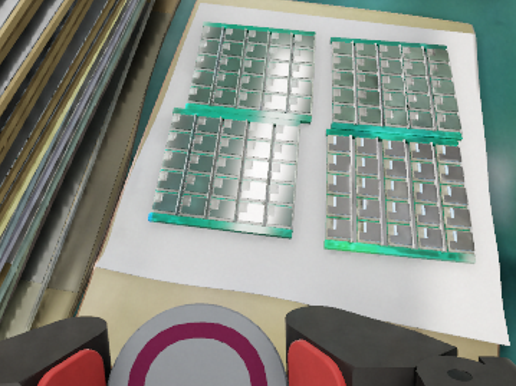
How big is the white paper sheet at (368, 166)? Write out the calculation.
Actual span ~ 26.4 cm
Edges: (152, 126), (488, 189)
Apparent span = sqrt((488 - 152)**2 + (189 - 126)**2) = 342 px
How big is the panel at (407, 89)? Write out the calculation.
Actual span ~ 10.2 cm
Edges: (332, 84), (455, 93)
Apparent span = sqrt((455 - 332)**2 + (93 - 84)**2) = 123 px
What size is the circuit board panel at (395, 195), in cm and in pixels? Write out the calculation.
Actual span ~ 10.3 cm
Edges: (326, 189), (468, 202)
Apparent span = sqrt((468 - 326)**2 + (202 - 189)**2) = 143 px
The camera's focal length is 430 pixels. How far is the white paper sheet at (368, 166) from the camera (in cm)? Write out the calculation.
Depth = focal length * actual span / apparent span = 430 * 26.4 / 342 = 33.2 cm
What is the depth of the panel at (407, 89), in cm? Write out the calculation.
Depth = focal length * actual span / apparent span = 430 * 10.2 / 123 = 35.7 cm
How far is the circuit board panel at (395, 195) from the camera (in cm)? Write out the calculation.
Depth = focal length * actual span / apparent span = 430 * 10.3 / 143 = 31.0 cm
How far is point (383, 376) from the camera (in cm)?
12.5
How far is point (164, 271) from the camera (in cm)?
29.7
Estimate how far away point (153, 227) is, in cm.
31.2
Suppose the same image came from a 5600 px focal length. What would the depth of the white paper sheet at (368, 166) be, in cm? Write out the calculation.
Depth = focal length * actual span / apparent span = 5600 * 26.4 / 342 = 432.3 cm
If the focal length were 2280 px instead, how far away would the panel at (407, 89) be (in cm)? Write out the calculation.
Depth = focal length * actual span / apparent span = 2280 * 10.2 / 123 = 189.1 cm
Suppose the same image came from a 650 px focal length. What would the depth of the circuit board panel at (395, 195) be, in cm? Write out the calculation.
Depth = focal length * actual span / apparent span = 650 * 10.3 / 143 = 46.8 cm
